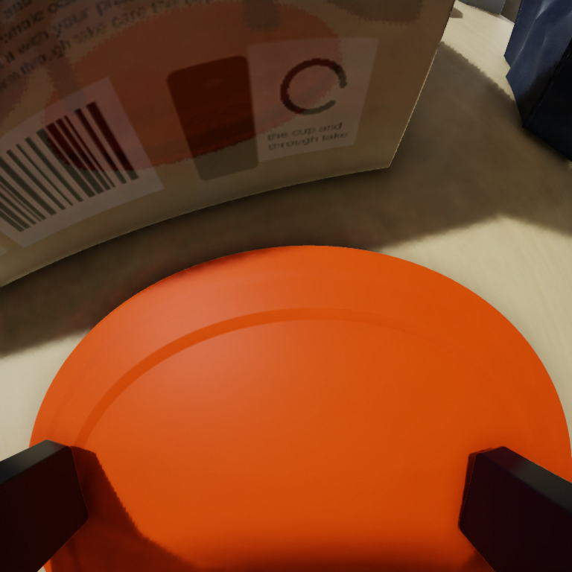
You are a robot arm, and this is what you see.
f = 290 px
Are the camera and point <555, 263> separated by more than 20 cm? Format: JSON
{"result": false}
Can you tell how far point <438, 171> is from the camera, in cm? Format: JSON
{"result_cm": 9.1}
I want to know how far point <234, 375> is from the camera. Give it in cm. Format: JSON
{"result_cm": 5.8}
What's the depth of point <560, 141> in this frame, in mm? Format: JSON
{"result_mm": 95}
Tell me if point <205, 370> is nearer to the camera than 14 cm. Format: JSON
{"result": true}
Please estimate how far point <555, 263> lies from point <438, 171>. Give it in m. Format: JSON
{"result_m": 0.059}
